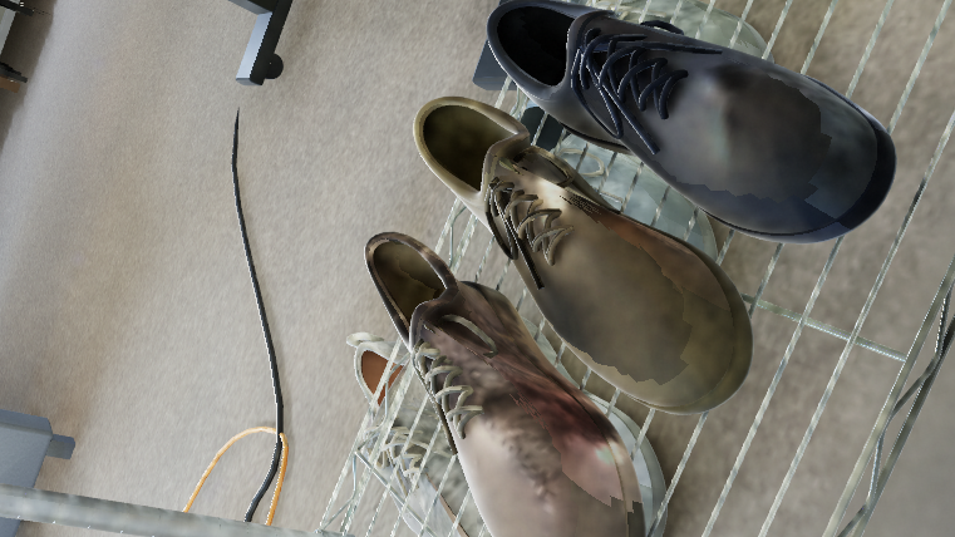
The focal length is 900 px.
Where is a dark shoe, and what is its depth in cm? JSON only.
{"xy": [806, 139], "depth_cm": 42.2}
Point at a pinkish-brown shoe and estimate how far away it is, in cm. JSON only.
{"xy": [572, 478], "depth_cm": 48.4}
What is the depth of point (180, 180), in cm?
193.2
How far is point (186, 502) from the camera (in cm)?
139.6
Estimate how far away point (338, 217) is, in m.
1.254
